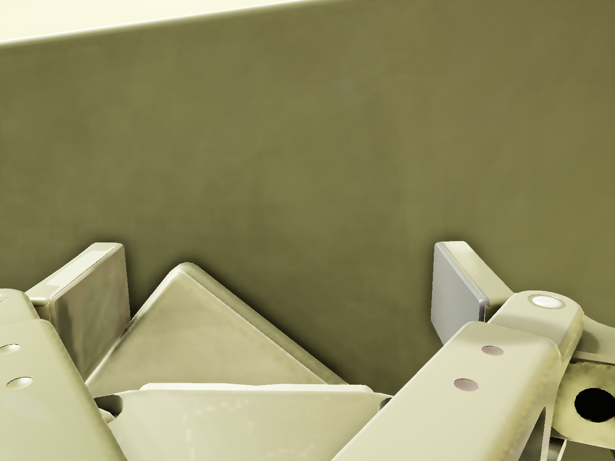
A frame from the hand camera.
[INFO] lens-to-pixel (521, 456) distance (centimeters): 6.5
[INFO] pixel (159, 98) camera depth (centimeters): 14.2
[INFO] distance camera to pixel (338, 283) (centimeters): 14.8
[INFO] pixel (593, 337) distance from pixel (512, 158) (centimeters): 7.3
[INFO] pixel (512, 158) range from camera (centimeters): 14.7
